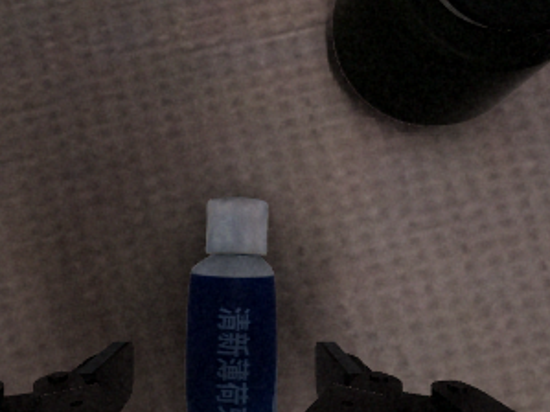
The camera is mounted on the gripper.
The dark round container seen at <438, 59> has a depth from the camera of 142 millimeters.
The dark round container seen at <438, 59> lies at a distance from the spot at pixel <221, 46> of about 103 millimeters.
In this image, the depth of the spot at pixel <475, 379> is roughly 184 millimeters.
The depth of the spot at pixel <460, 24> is 140 millimeters.
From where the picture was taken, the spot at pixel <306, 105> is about 188 millimeters away.
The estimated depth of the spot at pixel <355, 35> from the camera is 164 millimeters.
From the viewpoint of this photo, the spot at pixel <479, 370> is 184 millimeters away.
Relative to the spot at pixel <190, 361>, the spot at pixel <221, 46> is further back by 41 millimeters.
